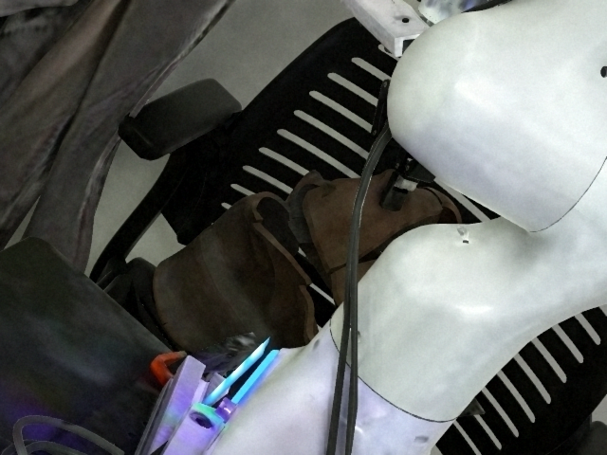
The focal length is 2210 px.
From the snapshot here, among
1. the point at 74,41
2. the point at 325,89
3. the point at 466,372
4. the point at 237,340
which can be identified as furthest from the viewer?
the point at 325,89

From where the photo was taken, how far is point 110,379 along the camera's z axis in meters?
1.70

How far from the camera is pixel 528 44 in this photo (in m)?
1.36

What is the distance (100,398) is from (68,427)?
0.25 meters

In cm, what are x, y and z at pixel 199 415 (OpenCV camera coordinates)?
(-7.4, 13.4, 156.8)

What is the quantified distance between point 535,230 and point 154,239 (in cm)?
117.3

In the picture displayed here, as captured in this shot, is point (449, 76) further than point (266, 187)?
No

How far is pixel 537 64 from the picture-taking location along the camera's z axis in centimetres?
136.0

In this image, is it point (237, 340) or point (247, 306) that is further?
point (247, 306)

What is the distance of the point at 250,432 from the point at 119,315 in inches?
13.64

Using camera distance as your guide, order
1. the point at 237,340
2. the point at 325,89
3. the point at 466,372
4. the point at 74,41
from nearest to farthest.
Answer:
1. the point at 466,372
2. the point at 237,340
3. the point at 74,41
4. the point at 325,89

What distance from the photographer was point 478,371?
145.1 cm

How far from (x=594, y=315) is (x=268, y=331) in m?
0.33

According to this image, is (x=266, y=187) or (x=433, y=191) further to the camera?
(x=266, y=187)

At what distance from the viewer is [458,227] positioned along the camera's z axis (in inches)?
58.49

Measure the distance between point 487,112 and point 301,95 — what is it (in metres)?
0.90

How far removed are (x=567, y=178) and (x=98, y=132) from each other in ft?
2.72

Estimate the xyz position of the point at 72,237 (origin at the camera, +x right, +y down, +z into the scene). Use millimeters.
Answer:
(-225, 10, 2152)

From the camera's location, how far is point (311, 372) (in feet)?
4.85

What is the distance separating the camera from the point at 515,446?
2.23 metres

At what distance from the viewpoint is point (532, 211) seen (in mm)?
1389

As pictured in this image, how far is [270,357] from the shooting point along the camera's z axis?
1542 mm

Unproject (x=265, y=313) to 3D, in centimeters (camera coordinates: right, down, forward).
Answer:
(-3.7, 8.3, 214.3)
